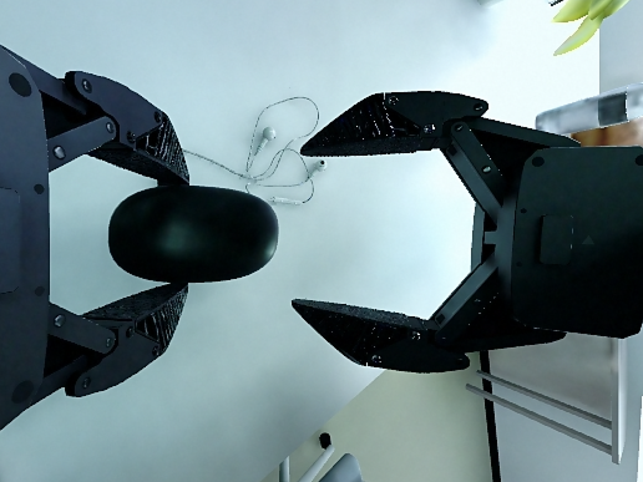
Prompt: Which is farther out, the black mouse at (237,245) or the green potted plant at (606,4)?
Response: The green potted plant

Prompt: Which is farther out, the point at (114,116) or the point at (519,202)?
Response: The point at (519,202)

Prompt: Which is farther out, the point at (490,288) or the point at (388,379)?
Response: The point at (388,379)

